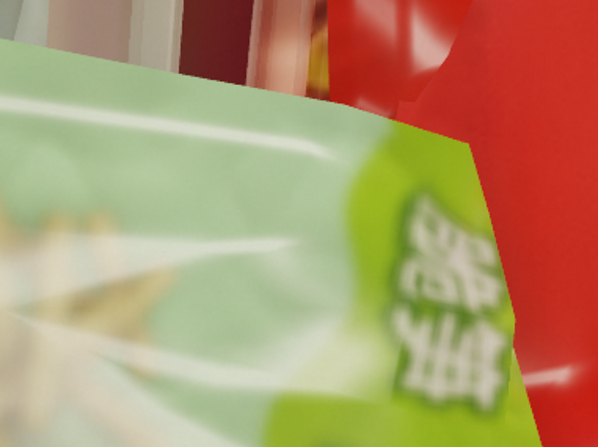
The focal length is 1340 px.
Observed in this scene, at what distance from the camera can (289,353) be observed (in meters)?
0.21

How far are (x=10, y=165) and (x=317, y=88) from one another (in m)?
0.17

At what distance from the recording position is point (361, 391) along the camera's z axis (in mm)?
214

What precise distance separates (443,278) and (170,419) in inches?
1.98

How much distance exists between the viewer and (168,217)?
0.644 feet

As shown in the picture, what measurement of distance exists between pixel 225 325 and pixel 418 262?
0.03 meters

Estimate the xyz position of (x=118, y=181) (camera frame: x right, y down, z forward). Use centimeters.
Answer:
(-2.6, -0.6, 19.2)

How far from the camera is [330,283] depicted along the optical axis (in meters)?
0.21

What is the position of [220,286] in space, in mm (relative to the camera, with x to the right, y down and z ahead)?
(-12, 9, 202)

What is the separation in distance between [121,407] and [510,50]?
114mm

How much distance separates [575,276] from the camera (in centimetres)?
26.5

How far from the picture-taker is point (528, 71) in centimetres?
26.6

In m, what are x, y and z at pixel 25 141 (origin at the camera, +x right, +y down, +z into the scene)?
(-0.037, -0.011, 0.187)

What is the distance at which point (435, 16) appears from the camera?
0.27m

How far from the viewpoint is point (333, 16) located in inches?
10.95

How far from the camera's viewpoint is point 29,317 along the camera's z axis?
0.19 metres
